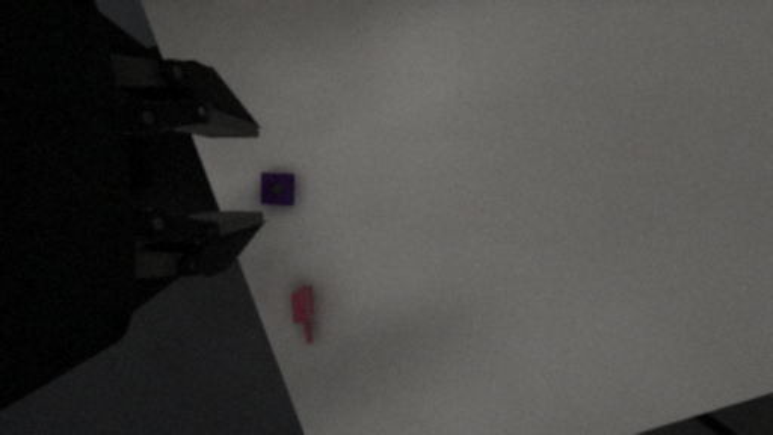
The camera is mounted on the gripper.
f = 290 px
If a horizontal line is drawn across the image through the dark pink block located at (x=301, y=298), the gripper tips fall above it.
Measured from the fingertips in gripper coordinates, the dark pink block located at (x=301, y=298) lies 0.02 meters to the right, 0.08 meters down and 0.03 meters forward.
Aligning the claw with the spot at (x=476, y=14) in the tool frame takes 0.13 meters to the right and 0.11 meters up.
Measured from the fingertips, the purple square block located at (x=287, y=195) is 0.05 meters away.
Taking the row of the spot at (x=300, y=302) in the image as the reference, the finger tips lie above it.
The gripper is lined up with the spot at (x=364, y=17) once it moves 0.06 meters to the right and 0.11 meters up.
